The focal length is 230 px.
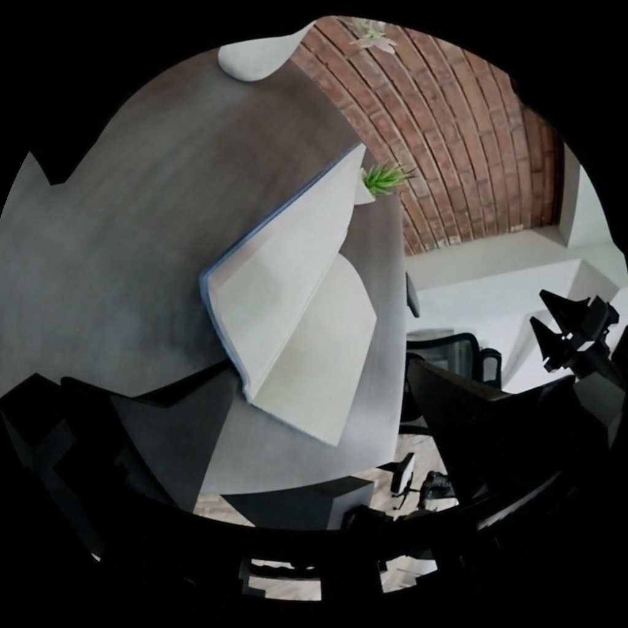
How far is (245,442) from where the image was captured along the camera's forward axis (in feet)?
0.555

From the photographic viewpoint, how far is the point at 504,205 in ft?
1.924

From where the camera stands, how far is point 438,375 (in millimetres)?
81

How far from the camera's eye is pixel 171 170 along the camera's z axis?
0.469 ft

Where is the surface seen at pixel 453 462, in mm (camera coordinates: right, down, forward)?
(55, 58, 63)

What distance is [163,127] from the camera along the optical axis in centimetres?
13.1

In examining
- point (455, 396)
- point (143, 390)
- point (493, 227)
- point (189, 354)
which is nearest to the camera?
point (455, 396)

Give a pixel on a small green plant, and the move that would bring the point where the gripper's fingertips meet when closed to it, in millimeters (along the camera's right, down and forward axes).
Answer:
(362, 194), offset (79, -238, 247)

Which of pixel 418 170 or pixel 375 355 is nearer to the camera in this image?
pixel 375 355

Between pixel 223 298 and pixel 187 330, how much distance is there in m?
0.115

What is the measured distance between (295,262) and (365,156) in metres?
0.622

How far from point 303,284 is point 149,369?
120mm

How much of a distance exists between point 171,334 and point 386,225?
54.4 cm

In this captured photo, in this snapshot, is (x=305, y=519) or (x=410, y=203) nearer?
(x=305, y=519)

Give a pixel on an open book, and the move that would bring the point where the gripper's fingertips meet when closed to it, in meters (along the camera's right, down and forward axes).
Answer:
(289, 274), offset (-0.017, -0.047, -0.001)

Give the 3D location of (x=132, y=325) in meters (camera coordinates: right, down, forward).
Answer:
(-0.122, 0.008, 0.118)

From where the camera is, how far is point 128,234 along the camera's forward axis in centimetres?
11.8

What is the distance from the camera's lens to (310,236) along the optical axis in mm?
120

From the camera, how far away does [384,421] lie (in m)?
0.377
